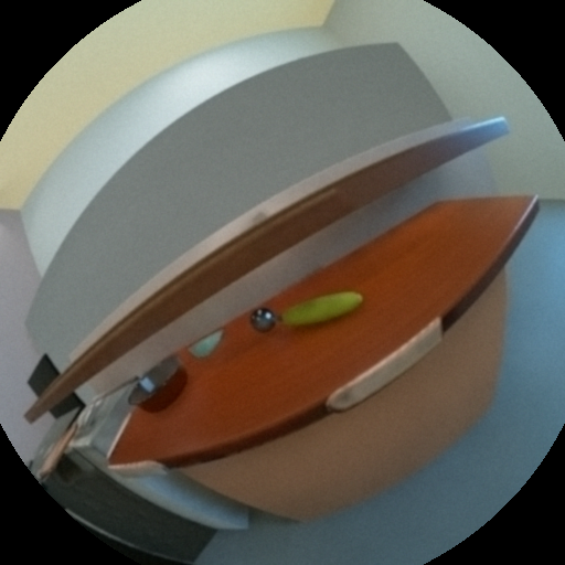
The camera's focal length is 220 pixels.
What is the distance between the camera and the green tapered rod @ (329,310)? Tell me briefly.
That's 24.6 cm.
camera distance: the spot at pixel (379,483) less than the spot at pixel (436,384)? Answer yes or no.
No.
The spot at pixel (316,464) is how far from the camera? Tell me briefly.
The camera is 26.1 cm from the spot at pixel (316,464).
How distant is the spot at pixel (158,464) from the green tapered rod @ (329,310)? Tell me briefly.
Looks like 27.7 cm.
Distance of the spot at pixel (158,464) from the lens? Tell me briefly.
I'd estimate 15.7 cm.
